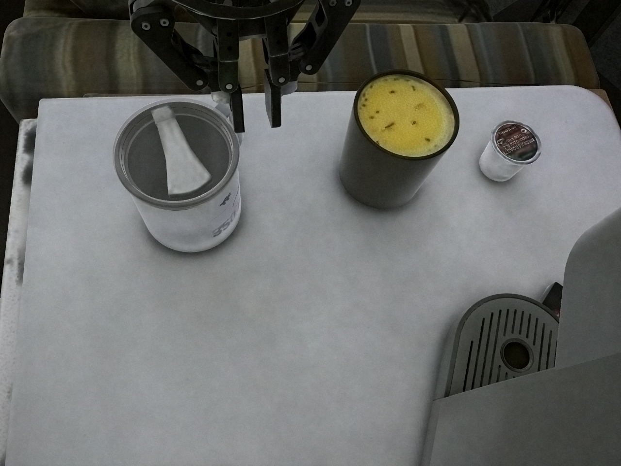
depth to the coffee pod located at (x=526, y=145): 49.1 cm
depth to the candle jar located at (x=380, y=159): 41.7 cm
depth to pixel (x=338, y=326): 45.2 cm
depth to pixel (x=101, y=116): 50.9 cm
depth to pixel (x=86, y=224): 46.4 cm
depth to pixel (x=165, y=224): 40.3 cm
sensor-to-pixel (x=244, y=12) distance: 23.6 cm
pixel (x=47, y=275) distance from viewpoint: 44.3 cm
